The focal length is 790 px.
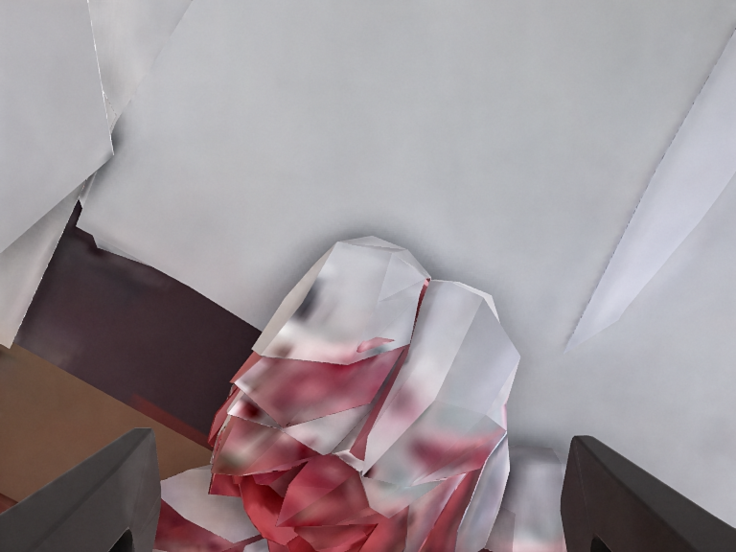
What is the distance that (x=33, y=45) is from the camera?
0.363 feet

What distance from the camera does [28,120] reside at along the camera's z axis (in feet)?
0.383

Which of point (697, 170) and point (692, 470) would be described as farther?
point (692, 470)

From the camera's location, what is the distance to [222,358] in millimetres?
151

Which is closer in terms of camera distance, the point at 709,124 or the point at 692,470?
the point at 709,124

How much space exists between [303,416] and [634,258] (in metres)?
0.063

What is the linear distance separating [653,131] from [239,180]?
6.6 cm

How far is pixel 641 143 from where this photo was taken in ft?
0.408

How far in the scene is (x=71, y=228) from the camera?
13.9 centimetres

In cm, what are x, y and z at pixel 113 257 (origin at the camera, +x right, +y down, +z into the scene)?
(-4.6, -0.3, 14.2)

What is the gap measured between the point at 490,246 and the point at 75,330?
79 mm

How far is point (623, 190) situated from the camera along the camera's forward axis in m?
0.128

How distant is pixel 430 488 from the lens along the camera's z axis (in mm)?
115

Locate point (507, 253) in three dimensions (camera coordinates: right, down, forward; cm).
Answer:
(2.4, -0.4, 13.4)

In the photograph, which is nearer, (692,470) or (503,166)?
(503,166)

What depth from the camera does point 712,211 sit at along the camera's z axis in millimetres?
129

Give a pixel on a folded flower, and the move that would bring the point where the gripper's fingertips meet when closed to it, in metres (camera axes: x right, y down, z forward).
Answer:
(397,392), offset (0.005, -0.012, -0.010)

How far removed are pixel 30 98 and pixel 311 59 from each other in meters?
0.042
